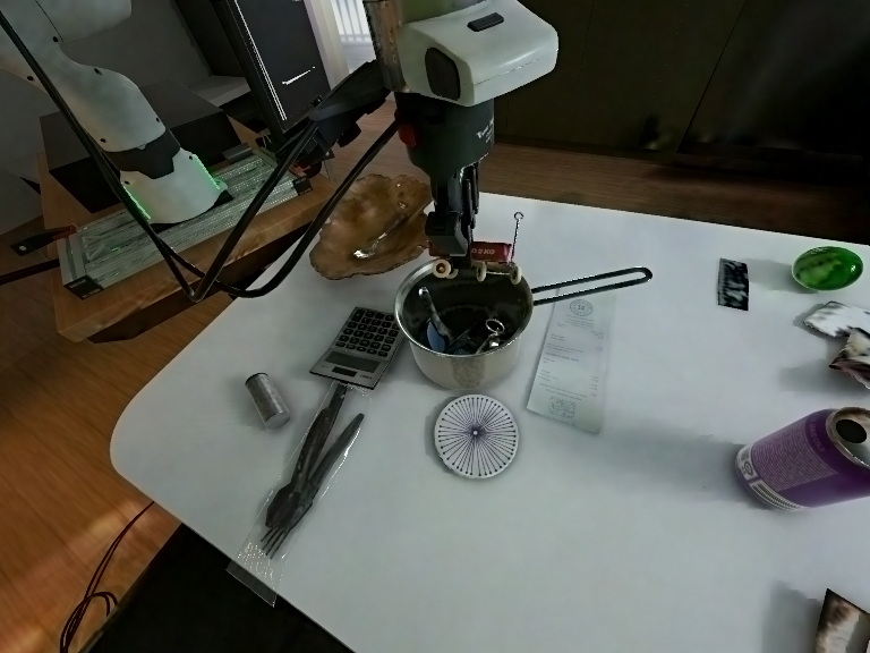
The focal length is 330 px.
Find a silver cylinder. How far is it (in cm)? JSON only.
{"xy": [272, 412], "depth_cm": 42.7}
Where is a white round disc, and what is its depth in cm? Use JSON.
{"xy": [486, 439], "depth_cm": 39.9}
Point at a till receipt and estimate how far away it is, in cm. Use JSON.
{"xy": [568, 390], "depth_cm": 43.2}
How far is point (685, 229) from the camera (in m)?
0.596
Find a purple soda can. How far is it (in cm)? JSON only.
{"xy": [787, 456], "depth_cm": 29.1}
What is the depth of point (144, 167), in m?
0.608
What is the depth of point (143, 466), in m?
0.436
